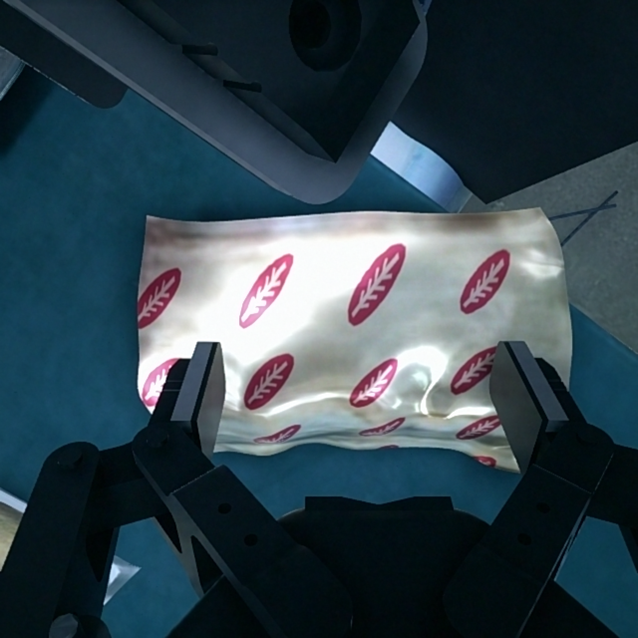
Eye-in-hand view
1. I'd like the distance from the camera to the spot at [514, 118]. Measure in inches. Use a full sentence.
The estimated depth of the spot at [514, 118] from the camera is 14.4 in.
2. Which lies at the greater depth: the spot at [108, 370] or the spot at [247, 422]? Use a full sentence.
In terms of distance to the camera, between the spot at [108, 370] and the spot at [247, 422] the larger belongs to the spot at [108, 370].
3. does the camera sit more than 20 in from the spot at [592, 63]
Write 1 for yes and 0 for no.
0
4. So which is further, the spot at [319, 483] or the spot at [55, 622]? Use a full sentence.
Comparing the spot at [319, 483] with the spot at [55, 622], the object at greater depth is the spot at [319, 483].
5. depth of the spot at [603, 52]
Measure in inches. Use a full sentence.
The z-distance from the camera to the spot at [603, 52] is 10.0 in.
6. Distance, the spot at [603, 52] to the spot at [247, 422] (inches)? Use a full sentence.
The direct distance between the spot at [603, 52] and the spot at [247, 422] works out to 9.4 in.
